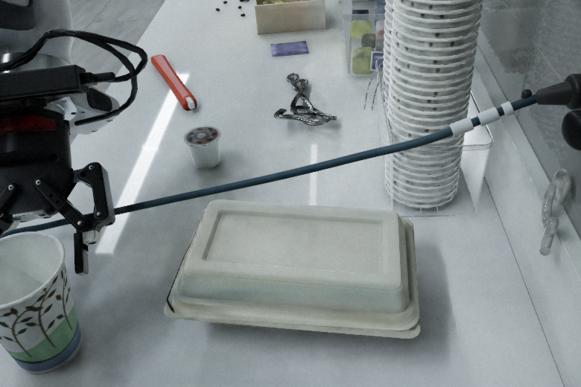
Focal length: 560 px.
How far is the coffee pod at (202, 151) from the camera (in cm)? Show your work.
True span ≈ 6.1 cm
Opposite edges: (202, 125), (202, 168)
Apparent span = 168 − 125 = 43 px
Depth = focal length × true span / apparent span = 560 × 6.1 / 43 = 79.4 cm
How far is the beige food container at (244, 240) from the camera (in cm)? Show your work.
True span ≈ 22.2 cm
Opposite edges: (183, 258), (417, 275)
Apparent span = √((417 − 183)² + (275 − 258)²) = 235 px
Depth = focal length × true span / apparent span = 560 × 22.2 / 235 = 52.9 cm
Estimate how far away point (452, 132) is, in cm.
46.8
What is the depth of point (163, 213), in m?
0.711
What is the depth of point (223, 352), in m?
0.537
